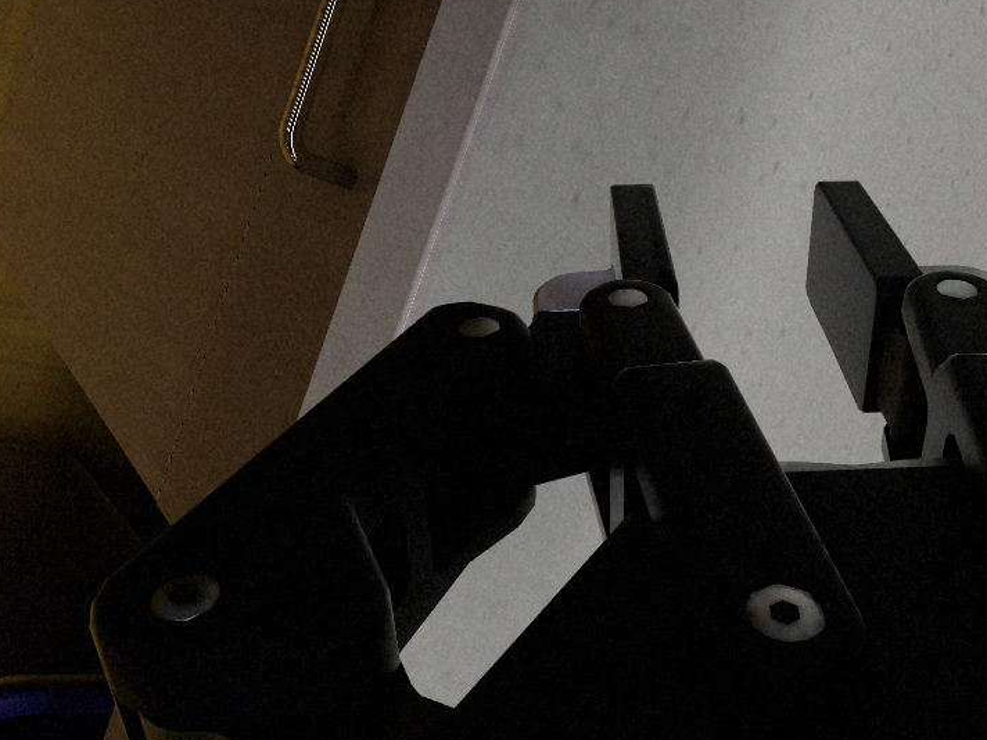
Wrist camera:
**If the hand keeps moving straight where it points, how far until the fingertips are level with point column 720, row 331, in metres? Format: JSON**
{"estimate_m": 0.141}

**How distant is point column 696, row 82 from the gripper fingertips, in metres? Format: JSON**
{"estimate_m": 0.146}

